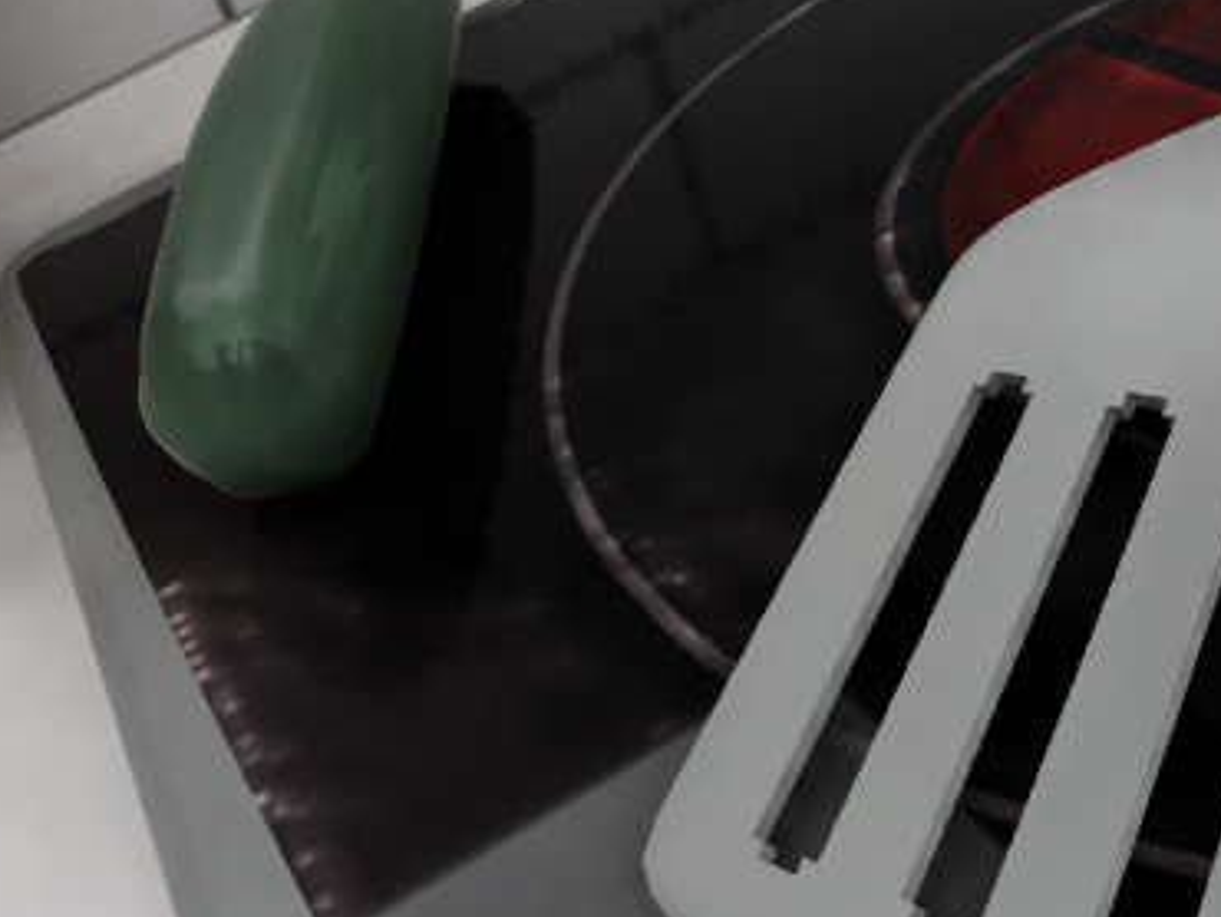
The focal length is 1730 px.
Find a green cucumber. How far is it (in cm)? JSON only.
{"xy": [278, 390], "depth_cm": 10.3}
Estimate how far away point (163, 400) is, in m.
0.107
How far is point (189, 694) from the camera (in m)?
0.102
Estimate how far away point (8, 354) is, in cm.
15.0
